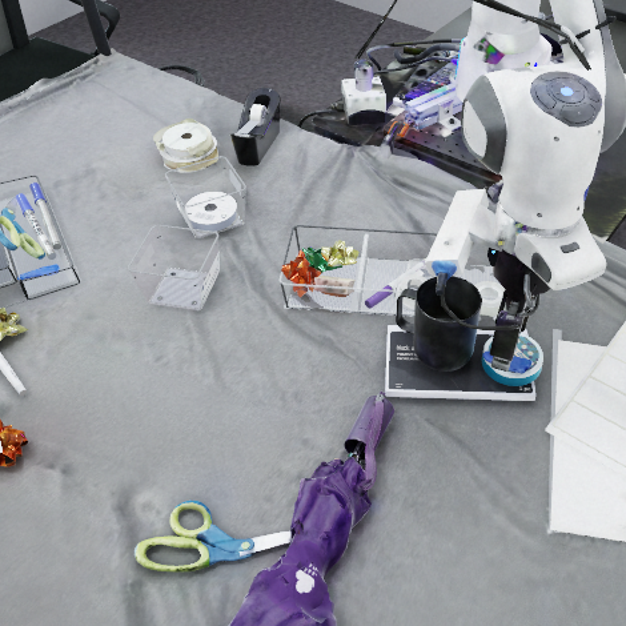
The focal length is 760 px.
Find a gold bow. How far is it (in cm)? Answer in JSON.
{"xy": [1, 320], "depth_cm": 103.8}
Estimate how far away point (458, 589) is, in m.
0.811
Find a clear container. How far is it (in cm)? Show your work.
Position in the image: (188, 181)
Edge pixels: (200, 162), (220, 231)
Apparent span = √((220 - 200)² + (231 - 162)²) = 72 px
Real span ≈ 11.7 cm
Distance from the camera = focal length · real span / apparent span = 760 · 11.7 / 72 = 123.5 cm
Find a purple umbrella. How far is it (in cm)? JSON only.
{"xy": [334, 517], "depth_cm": 80.6}
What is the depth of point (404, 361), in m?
1.008
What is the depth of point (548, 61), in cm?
139.8
